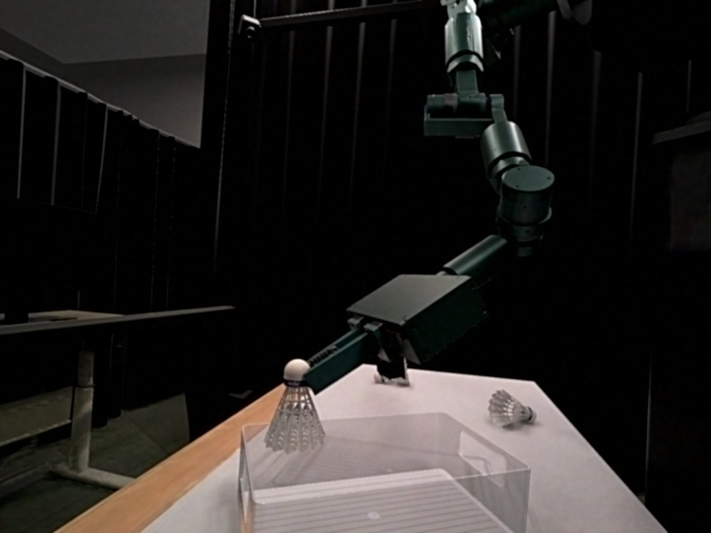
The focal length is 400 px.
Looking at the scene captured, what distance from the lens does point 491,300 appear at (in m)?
1.858

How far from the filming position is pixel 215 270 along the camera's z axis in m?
1.885

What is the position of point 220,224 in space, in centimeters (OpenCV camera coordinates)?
(-64.5, -20.3, 193.0)

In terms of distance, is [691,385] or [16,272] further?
[16,272]

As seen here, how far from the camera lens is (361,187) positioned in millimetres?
1961

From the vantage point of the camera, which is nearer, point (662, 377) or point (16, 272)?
point (662, 377)

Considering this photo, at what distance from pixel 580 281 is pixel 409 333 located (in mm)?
1745

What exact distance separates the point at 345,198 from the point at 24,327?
1.381 metres

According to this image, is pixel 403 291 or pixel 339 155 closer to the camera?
pixel 403 291

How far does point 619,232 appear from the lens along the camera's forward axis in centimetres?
181.0

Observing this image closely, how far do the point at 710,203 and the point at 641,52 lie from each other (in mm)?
292

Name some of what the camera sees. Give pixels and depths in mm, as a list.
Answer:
- white shuttlecock (291, 369): 389 mm

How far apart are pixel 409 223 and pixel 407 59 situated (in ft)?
2.629

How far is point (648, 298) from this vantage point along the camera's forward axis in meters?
1.833

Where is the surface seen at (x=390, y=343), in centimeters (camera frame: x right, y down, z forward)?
(3.6, 7.9, 41.4)

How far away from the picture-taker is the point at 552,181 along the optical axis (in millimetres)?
428

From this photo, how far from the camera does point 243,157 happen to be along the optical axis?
2.005 metres

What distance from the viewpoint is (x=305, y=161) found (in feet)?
6.858
